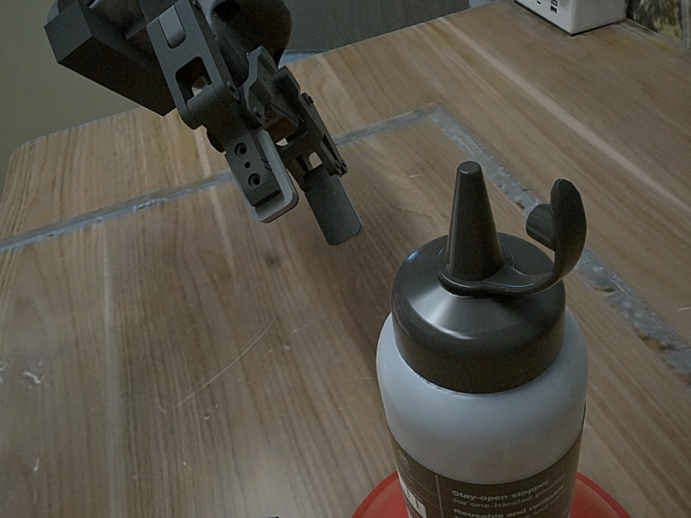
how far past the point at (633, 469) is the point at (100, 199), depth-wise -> around 0.299 m
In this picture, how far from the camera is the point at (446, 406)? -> around 0.163 m
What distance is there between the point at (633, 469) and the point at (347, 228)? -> around 0.205 m
